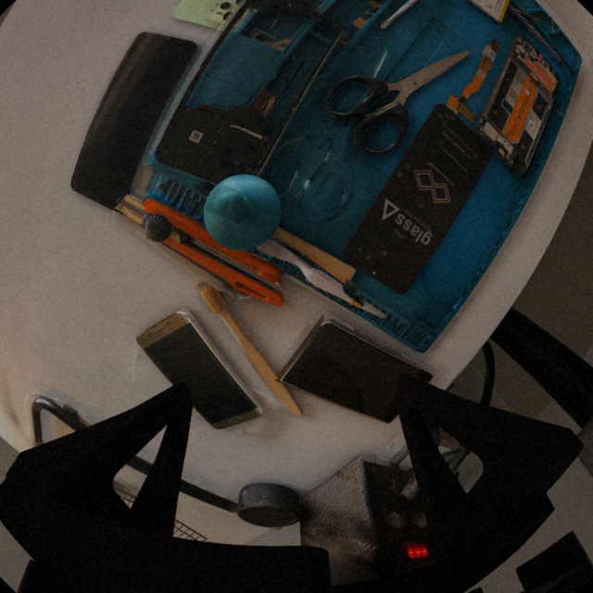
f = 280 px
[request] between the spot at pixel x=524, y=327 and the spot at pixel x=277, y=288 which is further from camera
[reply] The spot at pixel x=524, y=327.
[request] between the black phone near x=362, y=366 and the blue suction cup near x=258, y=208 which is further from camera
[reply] The black phone.
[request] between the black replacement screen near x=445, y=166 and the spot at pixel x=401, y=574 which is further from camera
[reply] The black replacement screen near x=445, y=166.
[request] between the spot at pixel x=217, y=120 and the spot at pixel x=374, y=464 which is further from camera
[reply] The spot at pixel x=374, y=464.
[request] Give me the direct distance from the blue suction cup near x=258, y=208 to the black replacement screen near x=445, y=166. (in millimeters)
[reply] 159 mm.
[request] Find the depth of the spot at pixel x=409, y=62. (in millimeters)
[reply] 162 mm.
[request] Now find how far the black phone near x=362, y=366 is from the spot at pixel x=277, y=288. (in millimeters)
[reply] 108 mm.
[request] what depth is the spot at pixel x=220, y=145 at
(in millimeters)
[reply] 176 mm.
